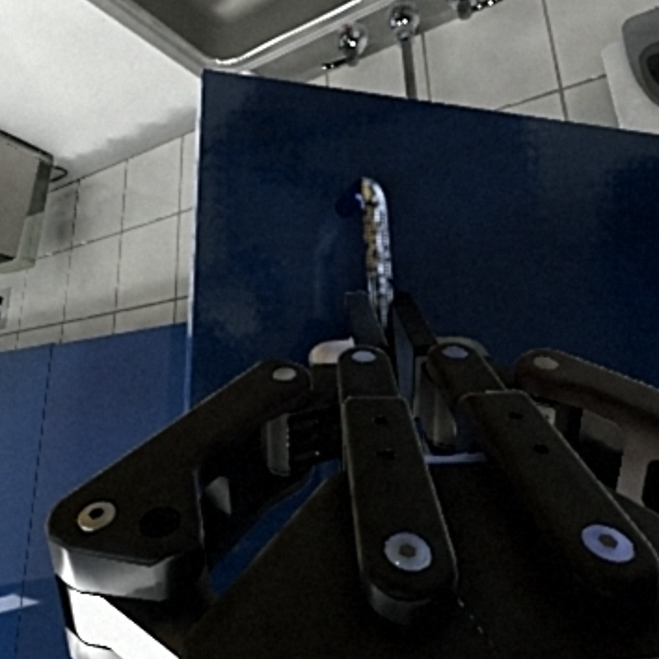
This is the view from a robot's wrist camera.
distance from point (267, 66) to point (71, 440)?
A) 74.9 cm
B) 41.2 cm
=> A
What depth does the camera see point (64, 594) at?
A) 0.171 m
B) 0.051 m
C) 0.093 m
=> C
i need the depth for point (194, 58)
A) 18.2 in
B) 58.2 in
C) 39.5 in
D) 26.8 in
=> C
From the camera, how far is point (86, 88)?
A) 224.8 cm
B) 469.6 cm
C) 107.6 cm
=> C
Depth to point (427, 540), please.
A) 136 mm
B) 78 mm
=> B
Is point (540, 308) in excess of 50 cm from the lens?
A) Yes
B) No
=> B
